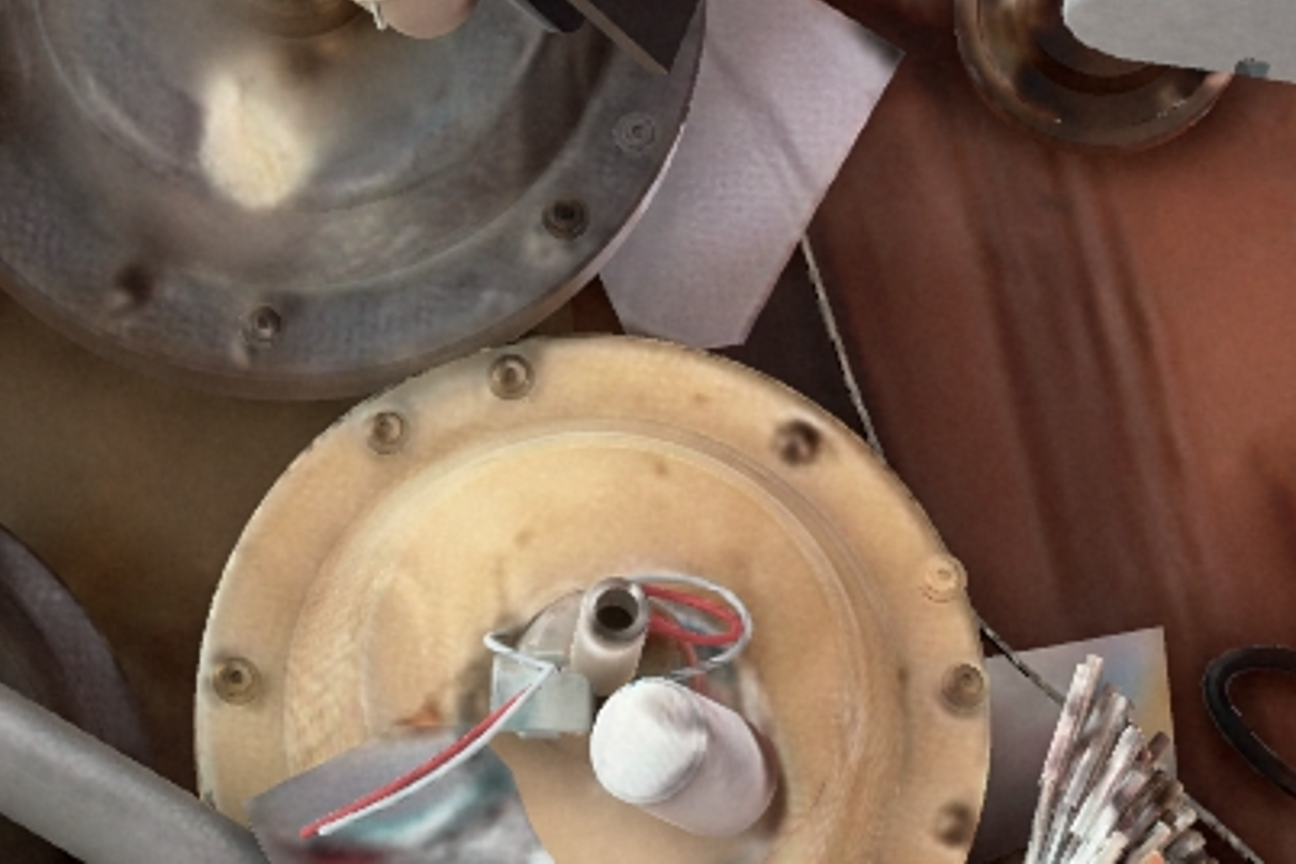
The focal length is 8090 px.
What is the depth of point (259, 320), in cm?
184.0
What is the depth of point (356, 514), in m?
1.84
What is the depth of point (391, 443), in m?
1.84
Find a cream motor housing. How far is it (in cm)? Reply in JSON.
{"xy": [704, 636], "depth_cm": 178.0}
